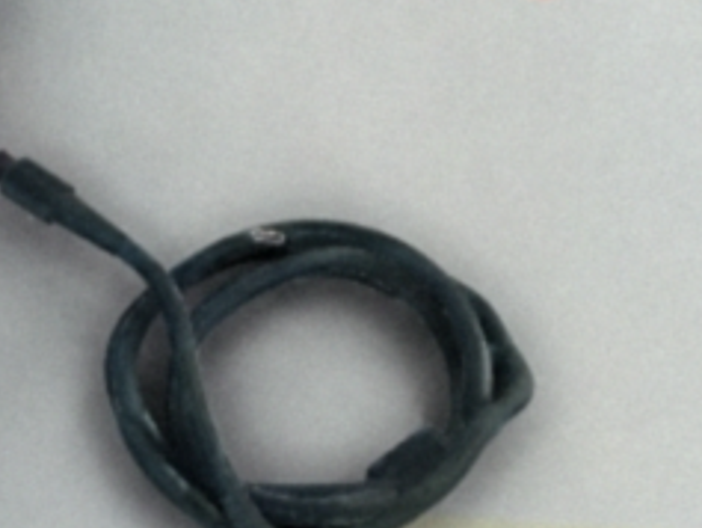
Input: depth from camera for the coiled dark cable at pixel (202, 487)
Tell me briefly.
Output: 18.6 centimetres.
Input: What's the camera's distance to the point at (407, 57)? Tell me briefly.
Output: Somewhere near 26.2 centimetres.
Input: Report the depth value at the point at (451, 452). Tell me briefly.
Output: Close to 18.9 centimetres.
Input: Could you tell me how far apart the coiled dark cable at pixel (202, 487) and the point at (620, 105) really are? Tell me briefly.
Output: Roughly 13.6 centimetres.
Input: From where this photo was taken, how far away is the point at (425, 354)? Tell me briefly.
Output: 21.6 centimetres.
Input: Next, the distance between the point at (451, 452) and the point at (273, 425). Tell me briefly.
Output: Estimated: 3.4 centimetres.
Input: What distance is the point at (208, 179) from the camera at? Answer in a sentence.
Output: It's 23.3 centimetres away.
